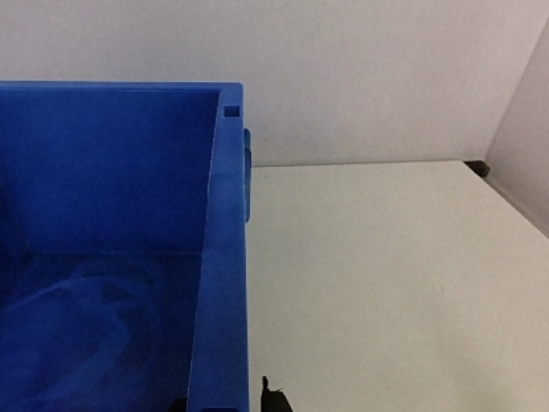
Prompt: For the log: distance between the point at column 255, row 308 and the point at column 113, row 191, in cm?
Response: about 14.1 cm

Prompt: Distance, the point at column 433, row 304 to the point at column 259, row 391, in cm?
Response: about 15.6 cm

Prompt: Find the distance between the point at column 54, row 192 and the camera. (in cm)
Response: about 22.0 cm

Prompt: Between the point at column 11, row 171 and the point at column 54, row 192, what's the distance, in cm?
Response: about 2.5 cm

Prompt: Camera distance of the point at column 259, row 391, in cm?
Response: about 25.3 cm

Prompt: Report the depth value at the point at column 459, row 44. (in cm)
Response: about 43.2 cm

